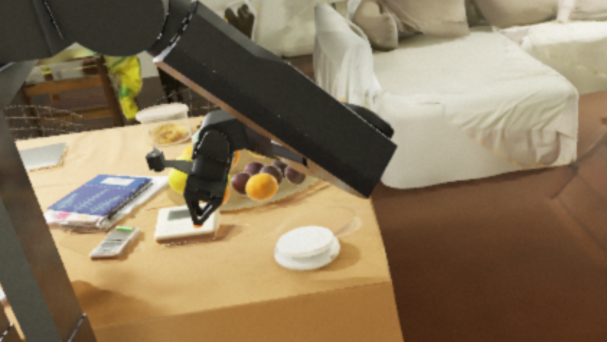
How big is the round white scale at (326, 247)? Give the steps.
Actual size ≈ 12.5 cm
Opposite edges: (275, 248), (340, 248)
Size in the image = 340 - 275 = 65 px
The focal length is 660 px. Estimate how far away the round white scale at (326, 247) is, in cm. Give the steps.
Distance from the camera = focal length * actual size / size in the image = 660 * 12.5 / 65 = 126.9 cm
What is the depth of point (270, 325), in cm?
119.5
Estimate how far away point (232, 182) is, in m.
1.553
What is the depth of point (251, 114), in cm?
83.5
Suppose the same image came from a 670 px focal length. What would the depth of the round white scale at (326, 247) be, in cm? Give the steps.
Distance from the camera = focal length * actual size / size in the image = 670 * 12.5 / 65 = 128.8 cm
